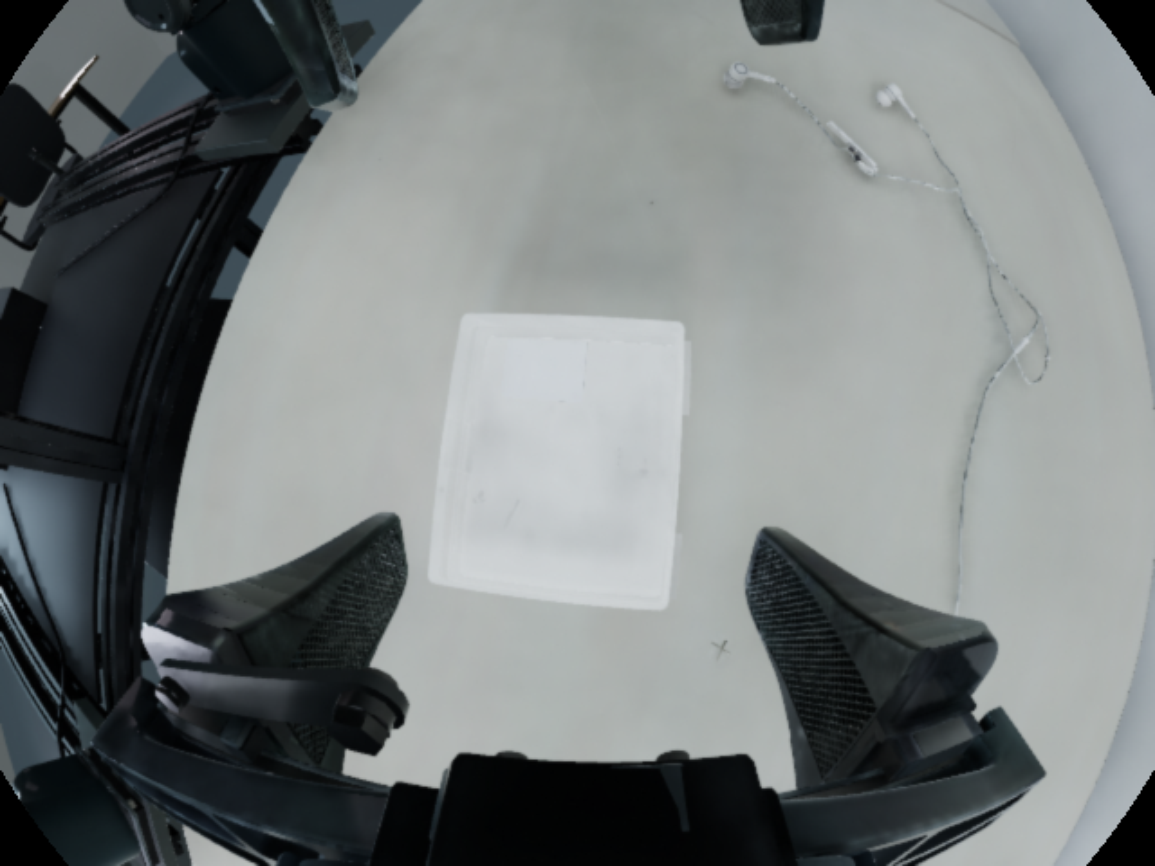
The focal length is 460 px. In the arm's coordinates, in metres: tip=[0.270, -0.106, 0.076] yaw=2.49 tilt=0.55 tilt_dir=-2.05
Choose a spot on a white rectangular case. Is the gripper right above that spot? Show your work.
White rectangular case: pixel (600, 475)
Where the gripper would land: (588, 544)
Error right in the image ~ 0.003 m
Error up in the image ~ 0.024 m
Image right, in the arm's axes = (cos(yaw), sin(yaw)) = (cos(2.49), sin(2.49)) = (-0.795, 0.606)
Image up, in the arm's axes = (-sin(yaw), cos(yaw)) = (-0.606, -0.795)
Move = error right * image right + error up * image up = 0.003 * (-0.795, 0.606) + 0.024 * (-0.606, -0.795) = (-0.017, -0.017) m
Goal = tip + move = (0.270, -0.106) + (-0.017, -0.017) = (0.253, -0.123) m
Length of the move = sqrt((-0.017)**2 + (-0.017)**2) = 0.024 m
Lined up (within 0.02 m)? 0.024 >= 0.02, so no
